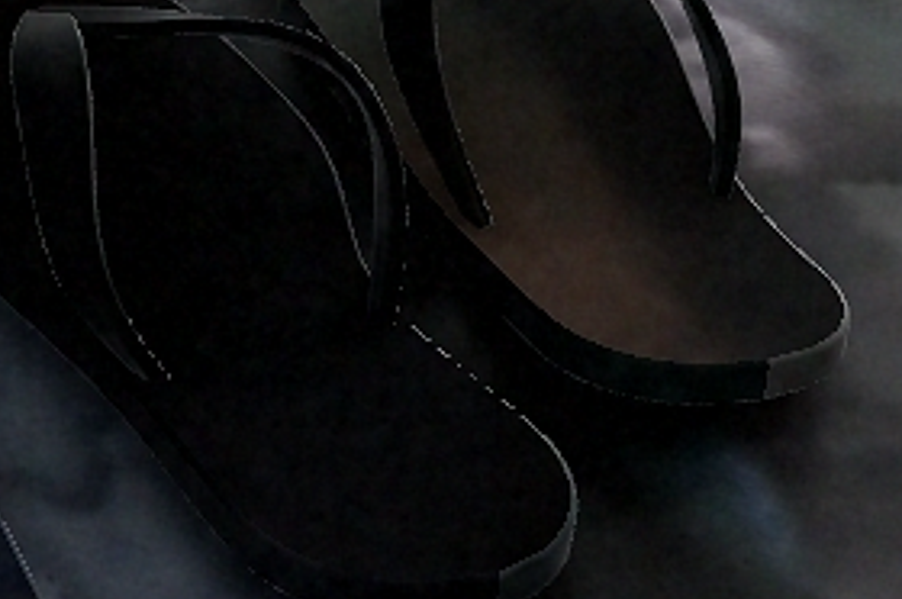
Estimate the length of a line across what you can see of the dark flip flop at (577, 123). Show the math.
Actual size ≈ 8.9 cm
Edges: (419, 228), (720, 29)
Apparent size = √((720 - 419)² + (228 - 29)²) = 361 px
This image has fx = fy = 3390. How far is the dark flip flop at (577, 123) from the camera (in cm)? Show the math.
Depth = focal length × actual size / apparent size = 3390 × 8.9 / 361 = 83.6 cm
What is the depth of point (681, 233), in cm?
80.7
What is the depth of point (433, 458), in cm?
73.2
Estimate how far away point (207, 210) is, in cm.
80.6
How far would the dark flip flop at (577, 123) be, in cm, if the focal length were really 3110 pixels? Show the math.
Depth = focal length × actual size / apparent size = 3110 × 8.9 / 361 = 76.7 cm
